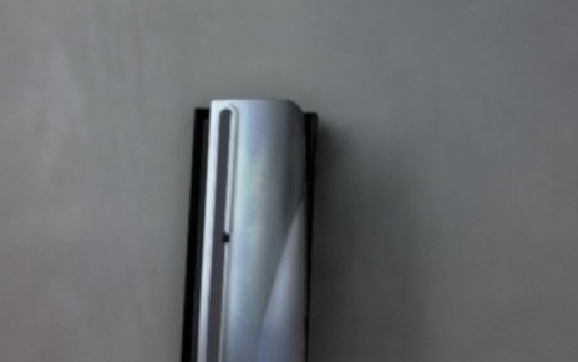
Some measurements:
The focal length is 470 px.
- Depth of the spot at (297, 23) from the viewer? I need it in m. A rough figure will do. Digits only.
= 0.23
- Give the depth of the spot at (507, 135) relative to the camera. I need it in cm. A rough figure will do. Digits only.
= 23
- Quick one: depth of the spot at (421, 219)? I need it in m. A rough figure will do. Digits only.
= 0.23
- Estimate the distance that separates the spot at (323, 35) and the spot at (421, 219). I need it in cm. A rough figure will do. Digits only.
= 10
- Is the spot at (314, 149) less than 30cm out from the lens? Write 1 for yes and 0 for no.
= 1
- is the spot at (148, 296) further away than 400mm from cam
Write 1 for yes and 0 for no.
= 0
